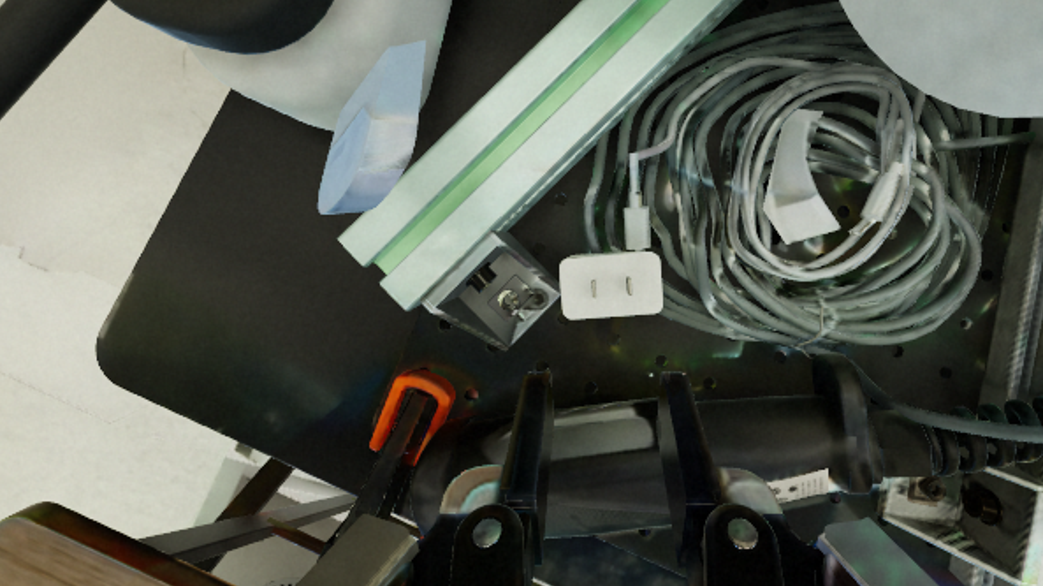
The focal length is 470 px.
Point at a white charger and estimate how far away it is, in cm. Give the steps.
Location: (641, 278)
Edge pixels: (561, 288), (660, 281)
Apparent size = sqrt((660 - 561)^2 + (288 - 281)^2) = 99 px
Real size ≈ 3.7 cm
Distance from the camera = focal length * real size / apparent size = 470 * 3.7 / 99 = 17.6 cm
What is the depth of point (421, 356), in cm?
22.4
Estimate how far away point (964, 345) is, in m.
0.225
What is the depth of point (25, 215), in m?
0.944
